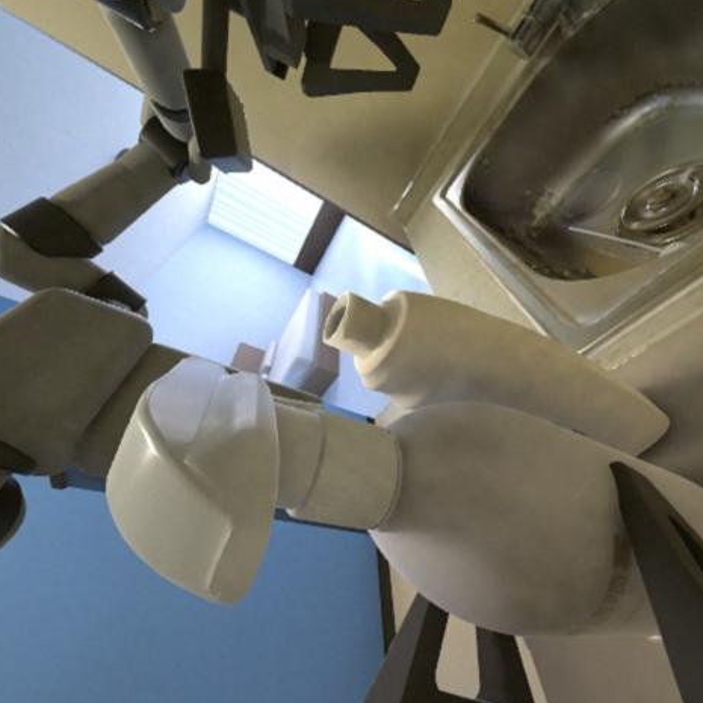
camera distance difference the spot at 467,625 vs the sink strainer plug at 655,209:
647 mm.
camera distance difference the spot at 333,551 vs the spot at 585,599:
1300 mm.
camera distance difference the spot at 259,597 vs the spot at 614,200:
680 mm.
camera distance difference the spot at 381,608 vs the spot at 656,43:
947 mm.
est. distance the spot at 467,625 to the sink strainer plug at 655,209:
1319 mm.
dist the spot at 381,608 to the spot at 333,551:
313 mm.
